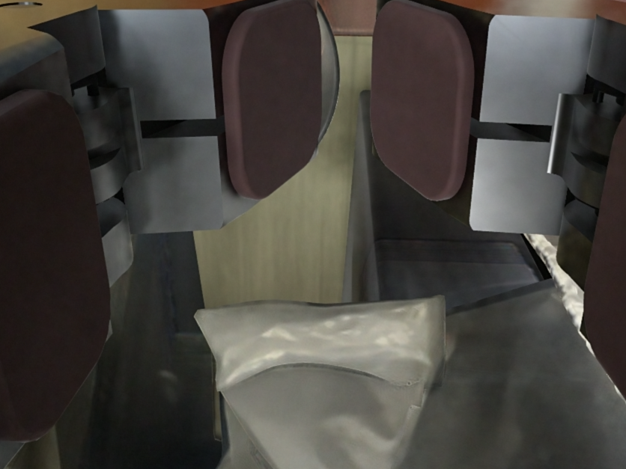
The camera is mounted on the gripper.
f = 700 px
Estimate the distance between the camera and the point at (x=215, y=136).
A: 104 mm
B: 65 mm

A

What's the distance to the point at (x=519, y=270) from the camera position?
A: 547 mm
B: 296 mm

A

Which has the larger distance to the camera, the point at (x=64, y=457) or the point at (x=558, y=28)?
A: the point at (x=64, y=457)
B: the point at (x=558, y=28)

A

